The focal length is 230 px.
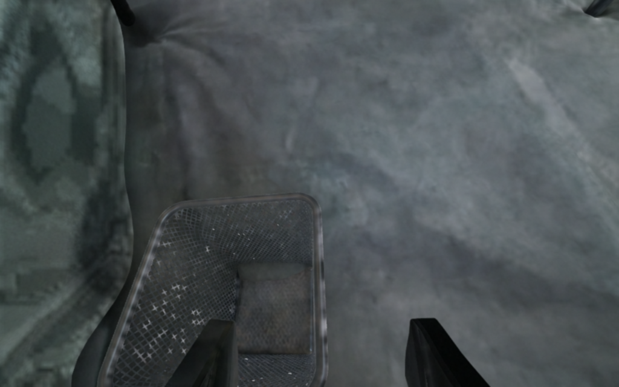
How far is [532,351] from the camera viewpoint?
0.159 meters

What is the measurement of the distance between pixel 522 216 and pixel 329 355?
7.66 inches

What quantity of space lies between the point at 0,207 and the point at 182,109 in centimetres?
16.1

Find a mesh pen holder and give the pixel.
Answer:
[295, 321]

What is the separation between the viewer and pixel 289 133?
0.230 m

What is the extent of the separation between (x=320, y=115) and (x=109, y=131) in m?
0.189

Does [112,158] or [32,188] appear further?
[112,158]

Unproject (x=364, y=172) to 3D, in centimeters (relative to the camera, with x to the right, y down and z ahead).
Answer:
(5.1, -2.0, 21.4)

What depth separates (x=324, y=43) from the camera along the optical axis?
247mm

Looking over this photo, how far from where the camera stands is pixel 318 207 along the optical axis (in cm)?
12.9

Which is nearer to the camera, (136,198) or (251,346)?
(251,346)

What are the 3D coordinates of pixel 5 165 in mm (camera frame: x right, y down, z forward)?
(-159, -15, 119)

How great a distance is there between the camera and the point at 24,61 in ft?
0.446

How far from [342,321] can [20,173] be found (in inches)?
8.92

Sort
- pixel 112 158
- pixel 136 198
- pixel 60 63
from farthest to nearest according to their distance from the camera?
pixel 136 198
pixel 112 158
pixel 60 63

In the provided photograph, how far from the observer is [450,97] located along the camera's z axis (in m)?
0.220

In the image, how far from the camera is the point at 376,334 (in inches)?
6.97

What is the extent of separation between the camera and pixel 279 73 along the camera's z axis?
0.242 metres
